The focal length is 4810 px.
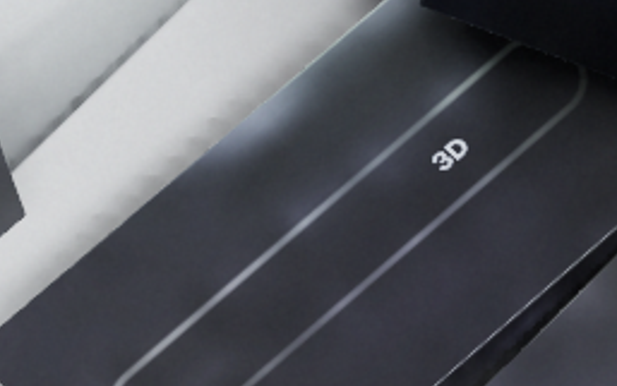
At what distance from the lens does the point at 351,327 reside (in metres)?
1.35

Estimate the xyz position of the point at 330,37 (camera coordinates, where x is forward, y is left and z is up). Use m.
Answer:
(1.474, -0.007, 0.048)

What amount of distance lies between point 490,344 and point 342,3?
17.2 cm

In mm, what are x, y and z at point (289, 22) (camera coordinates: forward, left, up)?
(1477, 6, 52)

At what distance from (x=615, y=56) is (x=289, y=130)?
96 mm

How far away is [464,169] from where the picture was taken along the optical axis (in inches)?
53.78

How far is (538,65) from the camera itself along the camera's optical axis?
4.520 feet

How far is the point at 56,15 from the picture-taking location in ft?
4.78

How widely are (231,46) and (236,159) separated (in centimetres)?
10.7

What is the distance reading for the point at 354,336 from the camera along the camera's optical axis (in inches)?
53.04

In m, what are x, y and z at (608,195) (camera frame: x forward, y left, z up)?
(1.358, -0.085, -0.001)

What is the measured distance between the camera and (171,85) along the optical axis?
57.96 inches

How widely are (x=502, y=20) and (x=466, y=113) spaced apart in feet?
0.10

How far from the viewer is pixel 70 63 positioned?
1485 millimetres

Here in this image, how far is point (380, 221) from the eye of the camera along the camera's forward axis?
1.36 meters

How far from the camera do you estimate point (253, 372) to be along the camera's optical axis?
4.415 feet
